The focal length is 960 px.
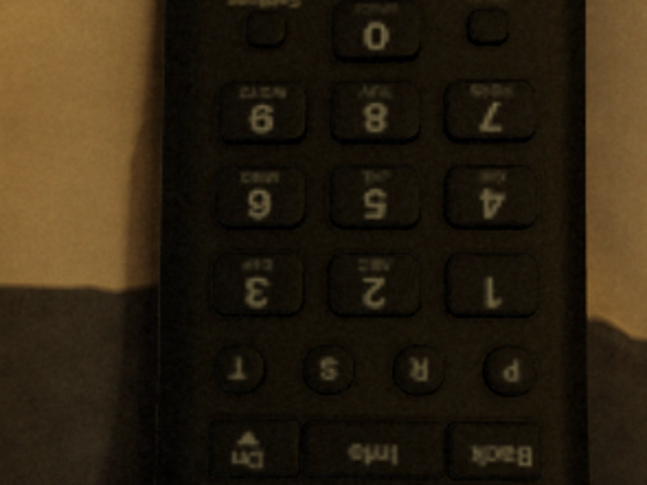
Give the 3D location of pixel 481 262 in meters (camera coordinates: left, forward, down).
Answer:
(-0.017, 0.102, 0.002)

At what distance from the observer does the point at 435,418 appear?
10.1 cm

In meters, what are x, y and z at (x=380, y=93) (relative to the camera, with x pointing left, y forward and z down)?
(-0.006, 0.107, -0.016)

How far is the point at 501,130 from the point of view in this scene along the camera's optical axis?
0.105 m

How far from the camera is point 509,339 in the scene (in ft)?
0.335

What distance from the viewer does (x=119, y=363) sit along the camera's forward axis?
0.390ft

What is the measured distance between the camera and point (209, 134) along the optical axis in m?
0.109

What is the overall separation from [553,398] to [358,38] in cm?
4.5

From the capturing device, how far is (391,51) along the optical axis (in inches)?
4.25

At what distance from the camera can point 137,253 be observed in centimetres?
12.2

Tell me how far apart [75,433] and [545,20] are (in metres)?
0.073

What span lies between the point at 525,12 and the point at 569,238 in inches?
1.03

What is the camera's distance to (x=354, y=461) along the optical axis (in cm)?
10.0
